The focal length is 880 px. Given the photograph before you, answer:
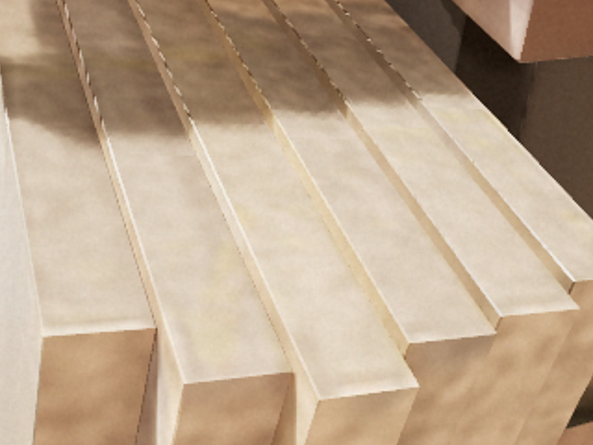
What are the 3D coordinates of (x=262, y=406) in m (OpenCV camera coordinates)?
(-0.005, 0.026, 0.128)

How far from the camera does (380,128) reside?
17.5cm

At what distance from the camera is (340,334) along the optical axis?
13.0 centimetres

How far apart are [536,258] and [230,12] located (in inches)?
4.07

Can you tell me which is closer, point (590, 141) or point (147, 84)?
point (147, 84)

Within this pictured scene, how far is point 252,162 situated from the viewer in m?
0.165

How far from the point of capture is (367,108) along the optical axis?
0.595 ft

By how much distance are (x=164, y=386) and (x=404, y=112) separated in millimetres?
82

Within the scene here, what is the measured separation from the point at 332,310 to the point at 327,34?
0.310 ft

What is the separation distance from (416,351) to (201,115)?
0.070 metres

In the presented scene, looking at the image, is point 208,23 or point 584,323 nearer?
point 584,323

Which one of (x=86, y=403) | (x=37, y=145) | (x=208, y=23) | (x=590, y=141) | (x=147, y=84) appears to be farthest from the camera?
(x=590, y=141)

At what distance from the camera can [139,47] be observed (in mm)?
200

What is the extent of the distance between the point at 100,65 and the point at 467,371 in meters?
0.101

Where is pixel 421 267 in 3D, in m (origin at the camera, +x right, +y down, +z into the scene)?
(0.020, 0.007, 0.143)

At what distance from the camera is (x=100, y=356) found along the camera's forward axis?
13.2 centimetres

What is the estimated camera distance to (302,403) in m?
0.124

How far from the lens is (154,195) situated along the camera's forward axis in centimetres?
15.4

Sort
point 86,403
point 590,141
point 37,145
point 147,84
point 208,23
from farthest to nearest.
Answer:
point 590,141 → point 208,23 → point 147,84 → point 37,145 → point 86,403

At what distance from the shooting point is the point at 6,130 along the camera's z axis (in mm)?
169

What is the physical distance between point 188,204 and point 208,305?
26mm

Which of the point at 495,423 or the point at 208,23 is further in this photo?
the point at 208,23

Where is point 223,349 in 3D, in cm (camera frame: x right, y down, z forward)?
(-1.0, 1.8, 12.7)
